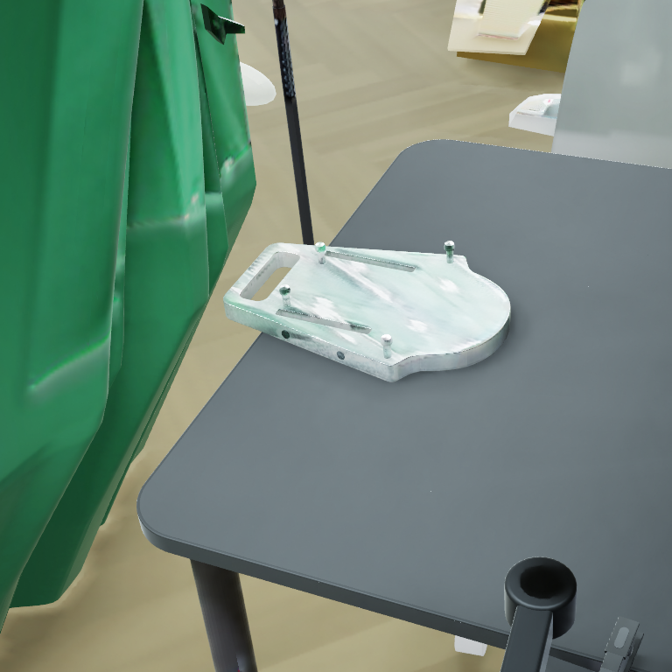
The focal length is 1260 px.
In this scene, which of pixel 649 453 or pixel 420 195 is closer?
pixel 649 453

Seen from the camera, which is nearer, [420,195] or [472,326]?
[472,326]

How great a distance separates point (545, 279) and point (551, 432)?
23.0 cm

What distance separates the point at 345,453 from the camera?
43.10 inches

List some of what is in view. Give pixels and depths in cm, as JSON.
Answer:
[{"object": "pale board", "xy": [411, 304], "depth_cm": 122.6}]

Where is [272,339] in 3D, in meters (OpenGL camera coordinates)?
(-0.062, -0.003, -1.235)

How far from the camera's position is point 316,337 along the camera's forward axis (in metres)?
1.197

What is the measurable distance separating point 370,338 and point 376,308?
0.155 ft

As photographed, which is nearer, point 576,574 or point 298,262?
point 576,574

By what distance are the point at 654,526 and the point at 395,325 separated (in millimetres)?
324

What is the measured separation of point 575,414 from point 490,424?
7.5 centimetres

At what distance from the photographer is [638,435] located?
1080mm

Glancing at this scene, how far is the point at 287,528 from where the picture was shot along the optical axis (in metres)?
1.030

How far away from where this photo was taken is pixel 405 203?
141.3 cm

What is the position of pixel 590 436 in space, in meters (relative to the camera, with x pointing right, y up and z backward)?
(0.219, -0.086, -1.084)

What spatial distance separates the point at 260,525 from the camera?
103.5 centimetres

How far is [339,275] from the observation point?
1.276 m

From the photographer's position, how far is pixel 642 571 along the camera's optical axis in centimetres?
96.0
